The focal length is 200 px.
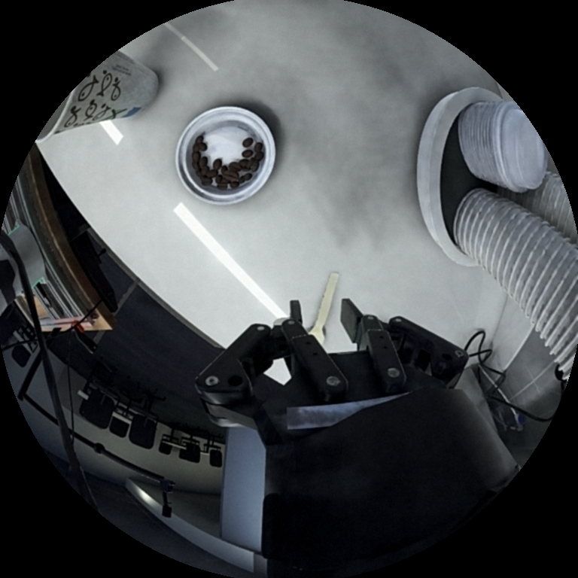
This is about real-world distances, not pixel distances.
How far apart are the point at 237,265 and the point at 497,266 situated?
28.4cm

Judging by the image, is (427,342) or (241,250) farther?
(241,250)

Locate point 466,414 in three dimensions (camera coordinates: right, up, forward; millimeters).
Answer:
(42, -29, 28)

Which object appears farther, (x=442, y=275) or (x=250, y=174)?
(x=442, y=275)

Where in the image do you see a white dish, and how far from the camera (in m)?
(223, 127), 0.138 m

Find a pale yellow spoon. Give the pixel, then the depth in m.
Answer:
[317,327], 0.296 m

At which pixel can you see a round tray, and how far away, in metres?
(437, 201), 0.149 metres

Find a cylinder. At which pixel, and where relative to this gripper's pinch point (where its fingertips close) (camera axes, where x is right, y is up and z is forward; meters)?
(472, 153), offset (0.152, 0.148, -0.063)

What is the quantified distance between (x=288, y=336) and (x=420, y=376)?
0.231 feet

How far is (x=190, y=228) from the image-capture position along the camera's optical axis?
0.204m

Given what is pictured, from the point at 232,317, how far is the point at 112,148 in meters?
0.290

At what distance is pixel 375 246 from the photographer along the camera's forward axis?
0.728ft

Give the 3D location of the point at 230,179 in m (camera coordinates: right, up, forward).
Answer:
(-0.053, 0.100, 0.161)

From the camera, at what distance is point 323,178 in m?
0.176

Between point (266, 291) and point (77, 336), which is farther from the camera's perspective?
point (77, 336)

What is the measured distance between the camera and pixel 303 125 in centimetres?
14.2

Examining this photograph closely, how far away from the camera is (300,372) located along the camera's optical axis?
0.083 metres

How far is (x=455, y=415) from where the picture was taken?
0.028m

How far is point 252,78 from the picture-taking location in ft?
0.359

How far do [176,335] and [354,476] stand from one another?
80.28 inches

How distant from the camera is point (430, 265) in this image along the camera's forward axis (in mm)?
237
